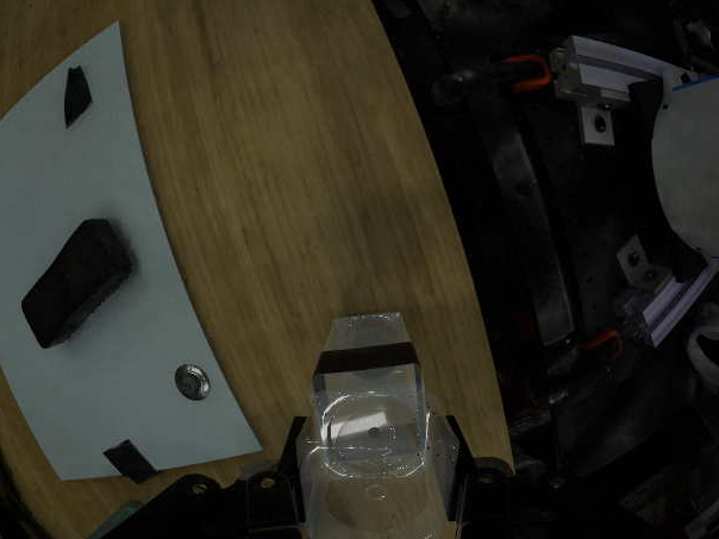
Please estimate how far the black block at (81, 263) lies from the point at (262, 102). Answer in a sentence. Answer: It comes to 179 millimeters.
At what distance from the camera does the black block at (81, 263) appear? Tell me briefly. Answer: Around 209 millimeters.
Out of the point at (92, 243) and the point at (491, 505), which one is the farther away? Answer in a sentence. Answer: I think the point at (92, 243).
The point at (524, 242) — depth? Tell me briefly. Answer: 274 millimeters from the camera.
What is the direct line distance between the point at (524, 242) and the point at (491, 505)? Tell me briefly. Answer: roughly 243 millimeters
